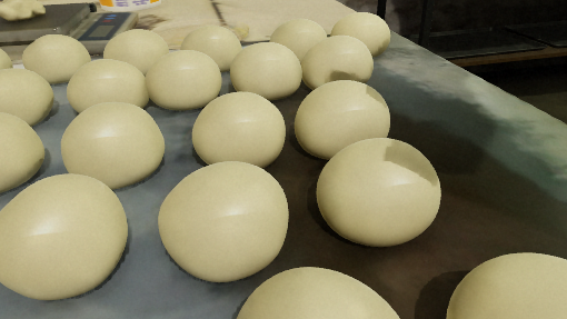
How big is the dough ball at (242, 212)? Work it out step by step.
True size ~ 5.6 cm
Edges: (166, 251), (284, 192)
Size in the image = sqrt((284 - 166)**2 + (251 - 192)**2) = 132 px
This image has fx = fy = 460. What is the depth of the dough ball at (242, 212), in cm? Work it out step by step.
Depth = focal length * true size / size in the image = 460 * 5.6 / 132 = 19.5 cm
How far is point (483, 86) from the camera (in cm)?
38.1
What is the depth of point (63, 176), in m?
0.202
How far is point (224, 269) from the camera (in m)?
0.186
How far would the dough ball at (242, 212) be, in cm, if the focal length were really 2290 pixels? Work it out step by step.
Depth = focal length * true size / size in the image = 2290 * 5.6 / 132 = 97.2 cm
